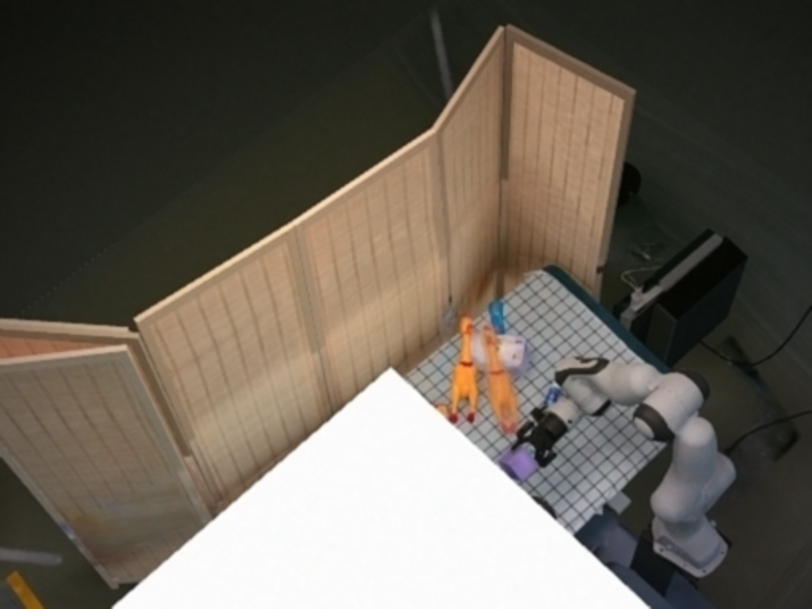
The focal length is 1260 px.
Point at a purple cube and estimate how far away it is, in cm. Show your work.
Position in the image: (519, 471)
Edges: (506, 450), (529, 474)
Size in pixels = √((529 - 506)² + (474 - 450)²) = 33 px
Actual size ≈ 9.4 cm
Distance = focal length · actual size / size in pixels = 1260 · 9.4 / 33 = 358.9 cm
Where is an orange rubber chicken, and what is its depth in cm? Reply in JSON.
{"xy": [467, 387], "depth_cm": 390.2}
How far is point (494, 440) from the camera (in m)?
3.889
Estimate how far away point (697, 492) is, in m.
3.305
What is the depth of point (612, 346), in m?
4.030
